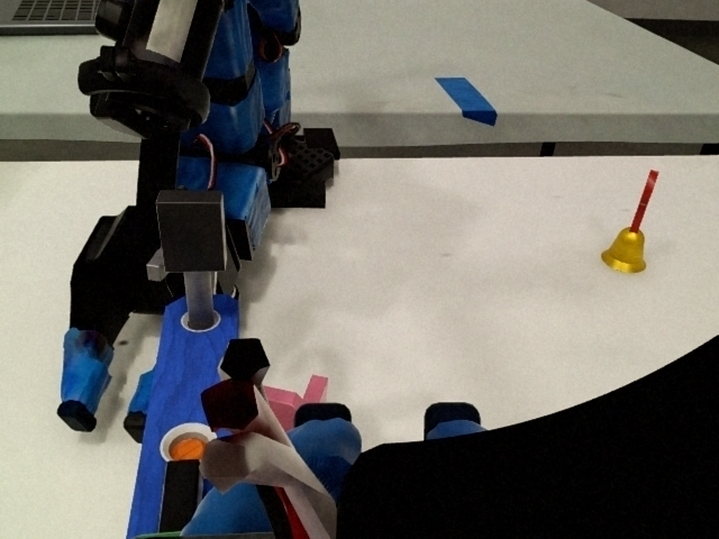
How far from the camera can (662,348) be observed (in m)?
0.344

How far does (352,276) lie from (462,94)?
365 millimetres

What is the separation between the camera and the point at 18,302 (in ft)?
1.125

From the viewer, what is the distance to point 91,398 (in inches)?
10.12

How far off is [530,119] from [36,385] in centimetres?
52.6

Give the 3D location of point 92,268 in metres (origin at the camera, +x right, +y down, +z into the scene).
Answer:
(-0.120, 0.000, 0.286)

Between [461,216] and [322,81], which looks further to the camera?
[322,81]

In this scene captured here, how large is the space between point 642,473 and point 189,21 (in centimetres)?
25.4

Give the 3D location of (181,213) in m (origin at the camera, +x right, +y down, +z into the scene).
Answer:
(-0.051, -0.016, 0.182)

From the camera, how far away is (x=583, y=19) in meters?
1.022

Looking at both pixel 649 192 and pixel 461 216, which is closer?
pixel 649 192

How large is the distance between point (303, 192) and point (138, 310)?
16.3 centimetres

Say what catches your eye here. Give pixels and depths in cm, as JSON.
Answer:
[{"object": "pin", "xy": [188, 212], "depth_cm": 18.2}, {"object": "bell", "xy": [630, 238], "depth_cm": 39.9}]

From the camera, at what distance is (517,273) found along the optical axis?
0.397m

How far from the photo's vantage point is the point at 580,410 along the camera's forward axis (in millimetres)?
17

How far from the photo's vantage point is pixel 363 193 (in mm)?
473

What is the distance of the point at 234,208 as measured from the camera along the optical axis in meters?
0.308

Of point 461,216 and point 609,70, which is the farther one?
point 609,70
